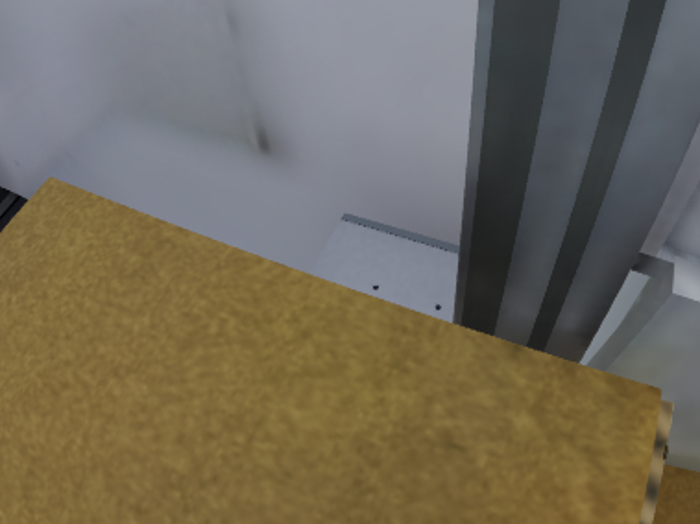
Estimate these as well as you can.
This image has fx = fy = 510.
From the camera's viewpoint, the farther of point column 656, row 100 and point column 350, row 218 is point column 350, row 218.
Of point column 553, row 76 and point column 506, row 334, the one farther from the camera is point column 506, row 334.
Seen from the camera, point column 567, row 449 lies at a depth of 18 centimeters.
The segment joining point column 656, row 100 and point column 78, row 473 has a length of 27 centimeters.
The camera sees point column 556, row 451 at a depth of 18 centimeters.
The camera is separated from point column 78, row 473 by 20 centimeters.
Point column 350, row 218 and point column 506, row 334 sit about 59 centimeters from each other.
